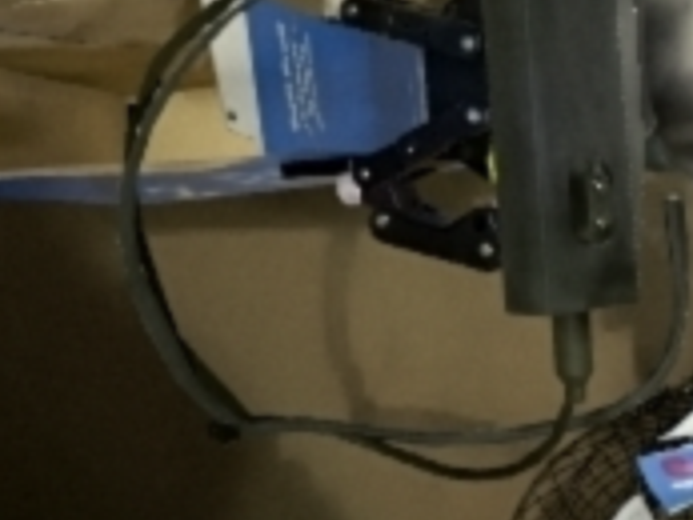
Which of these is closer to the viewer: the spot at pixel (522,118) or the spot at pixel (262,42)?
Answer:
spot at pixel (522,118)
Farther one, the spot at pixel (318,114) or the spot at pixel (278,326)?
Answer:
spot at pixel (278,326)
If I drew a straight line from the spot at pixel (262,42) to the spot at pixel (522,118), how long would it be (cm)? A rough figure will do. Digits only.
Answer:
11
How far is the spot at pixel (318,114) from the spot at pixel (278,326) (cm)? A rough figure will do. Digits only.
Answer:
26
